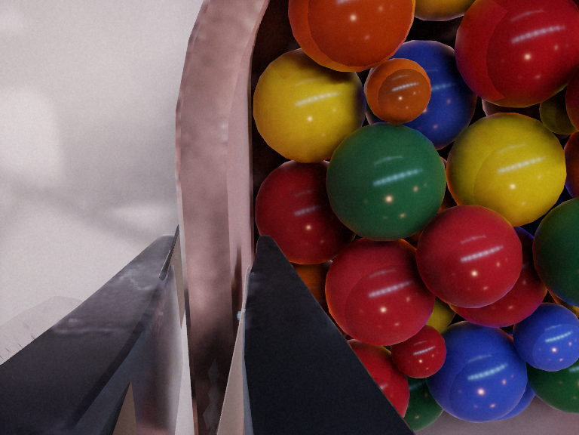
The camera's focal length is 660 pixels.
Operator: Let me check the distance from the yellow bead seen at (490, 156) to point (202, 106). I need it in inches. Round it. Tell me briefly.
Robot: From the yellow bead seen at (490, 156) to point (202, 106) it is 2in.
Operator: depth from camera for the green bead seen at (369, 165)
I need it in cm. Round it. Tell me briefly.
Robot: The green bead seen at (369, 165) has a depth from the camera of 9cm.
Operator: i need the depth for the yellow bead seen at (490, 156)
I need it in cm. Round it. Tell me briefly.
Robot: Seen from the camera, the yellow bead seen at (490, 156) lies at a depth of 9cm.
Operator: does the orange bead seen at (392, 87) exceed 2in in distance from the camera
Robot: Yes.
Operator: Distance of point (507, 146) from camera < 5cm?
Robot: No.
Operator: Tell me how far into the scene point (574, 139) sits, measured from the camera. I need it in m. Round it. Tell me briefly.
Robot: The depth of point (574, 139) is 0.10m.
